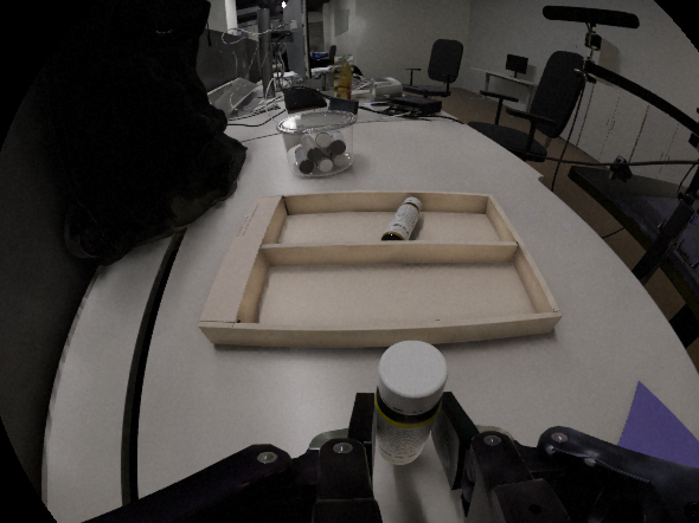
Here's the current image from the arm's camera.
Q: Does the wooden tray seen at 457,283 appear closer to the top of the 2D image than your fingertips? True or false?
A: True.
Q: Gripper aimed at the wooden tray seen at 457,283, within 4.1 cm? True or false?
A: False
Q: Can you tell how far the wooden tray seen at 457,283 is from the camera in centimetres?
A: I'd say 23.9 cm.
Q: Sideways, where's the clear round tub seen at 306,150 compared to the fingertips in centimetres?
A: Maybe 10.9 cm left.
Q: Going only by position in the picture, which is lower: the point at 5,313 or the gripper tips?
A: In the picture, the gripper tips appear lower than the point at 5,313.
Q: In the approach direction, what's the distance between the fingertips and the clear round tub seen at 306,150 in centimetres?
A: Something like 24.6 cm.
